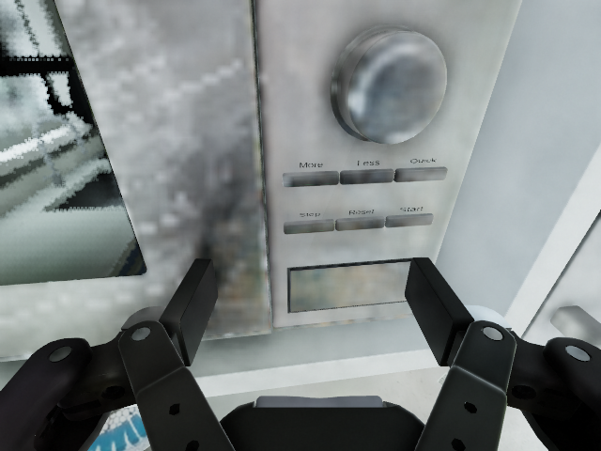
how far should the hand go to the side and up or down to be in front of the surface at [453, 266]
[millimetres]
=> About 102mm right and 39mm down.
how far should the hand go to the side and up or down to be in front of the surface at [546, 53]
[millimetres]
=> Go 104mm right and 88mm up.
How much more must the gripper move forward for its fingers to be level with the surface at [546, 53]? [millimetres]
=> About 32mm.
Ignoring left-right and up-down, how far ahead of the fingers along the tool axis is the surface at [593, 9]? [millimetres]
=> 17mm ahead.
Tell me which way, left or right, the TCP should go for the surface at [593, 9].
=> Should be right.
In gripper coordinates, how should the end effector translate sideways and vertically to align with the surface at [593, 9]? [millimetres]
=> It's 106mm right and 101mm up.
